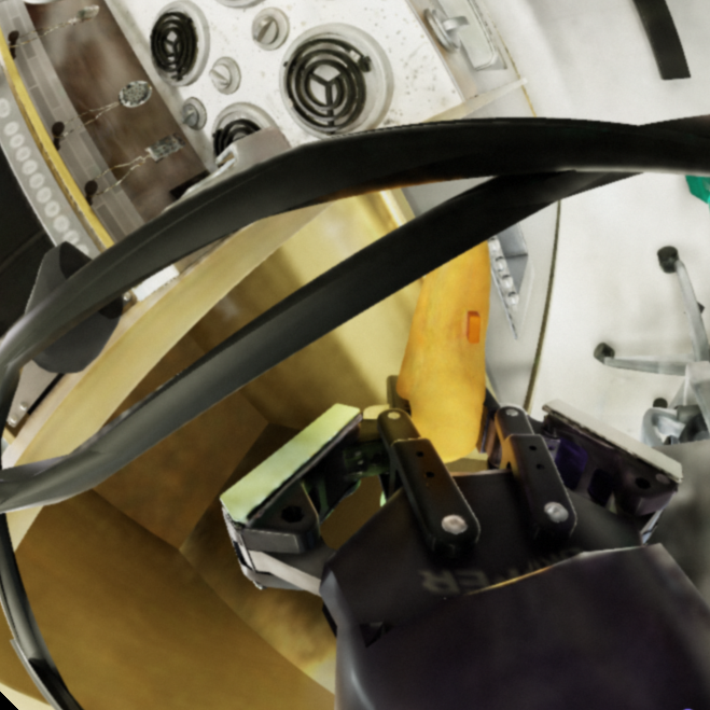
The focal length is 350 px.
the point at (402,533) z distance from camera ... 0.075 m
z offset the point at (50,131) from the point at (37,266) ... 0.056 m
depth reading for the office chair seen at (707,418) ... 0.376 m
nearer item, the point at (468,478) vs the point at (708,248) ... the point at (468,478)
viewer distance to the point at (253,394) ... 0.479 m
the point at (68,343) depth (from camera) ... 0.042 m
